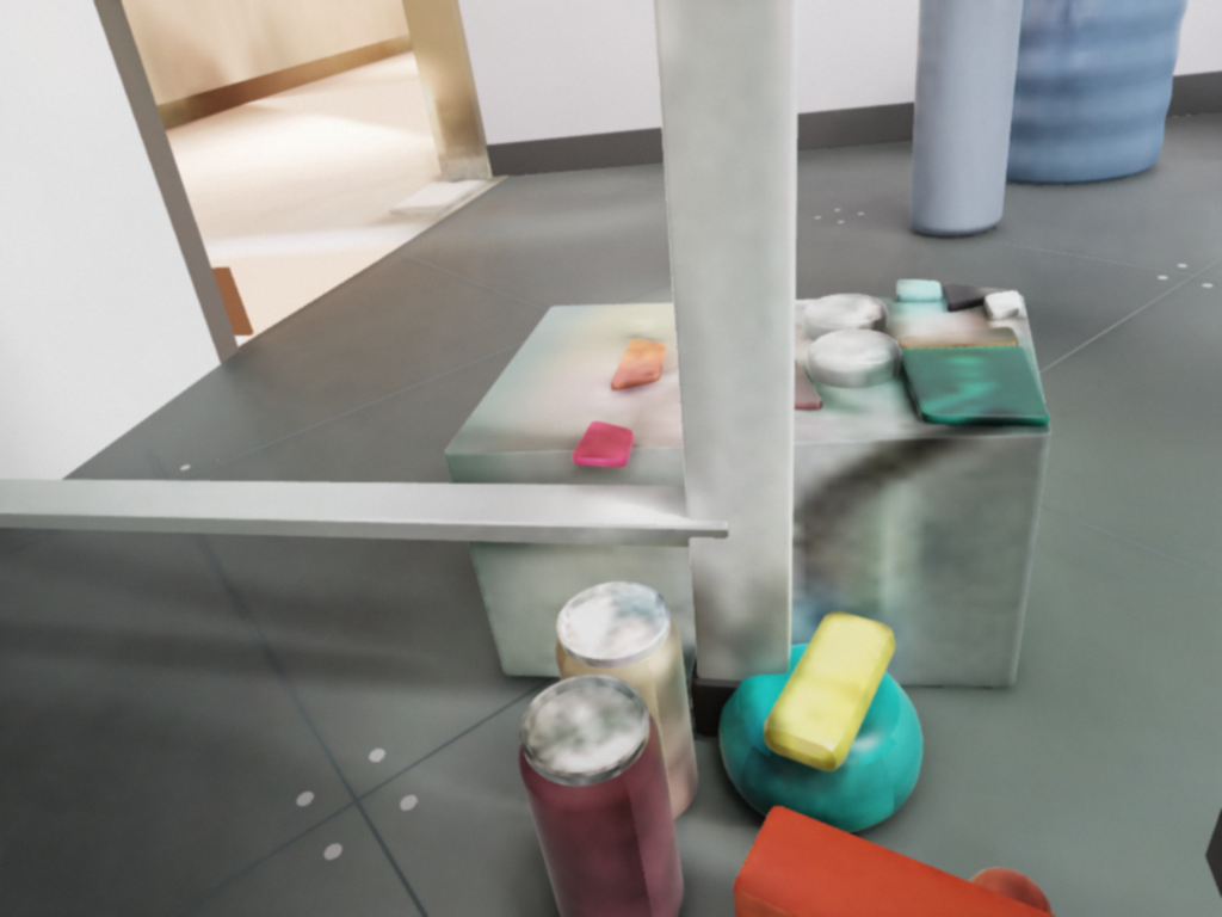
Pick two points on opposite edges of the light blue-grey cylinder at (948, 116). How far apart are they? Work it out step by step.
True size ≈ 11.8 cm
Edge pixels: (914, 115), (1010, 119)
Apparent size = √((1010 − 914)² + (119 − 115)²) = 96 px
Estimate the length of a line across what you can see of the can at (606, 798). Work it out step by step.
True size ≈ 6.0 cm
Edge pixels: (531, 810), (669, 789)
Apparent size = √((669 − 531)² + (810 − 789)²) = 140 px
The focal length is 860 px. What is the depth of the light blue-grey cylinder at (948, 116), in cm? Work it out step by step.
Distance from the camera = focal length × true size ÷ apparent size = 860 × 11.8 ÷ 96 = 105.7 cm
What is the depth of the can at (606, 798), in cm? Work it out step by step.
Distance from the camera = focal length × true size ÷ apparent size = 860 × 6.0 ÷ 140 = 36.9 cm
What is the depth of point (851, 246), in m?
1.186
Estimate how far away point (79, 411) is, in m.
0.918
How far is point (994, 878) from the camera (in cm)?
30.1
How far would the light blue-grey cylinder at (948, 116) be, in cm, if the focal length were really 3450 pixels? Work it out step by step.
Distance from the camera = focal length × true size ÷ apparent size = 3450 × 11.8 ÷ 96 = 424.1 cm
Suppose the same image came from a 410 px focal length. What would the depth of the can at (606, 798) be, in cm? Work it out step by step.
Distance from the camera = focal length × true size ÷ apparent size = 410 × 6.0 ÷ 140 = 17.6 cm
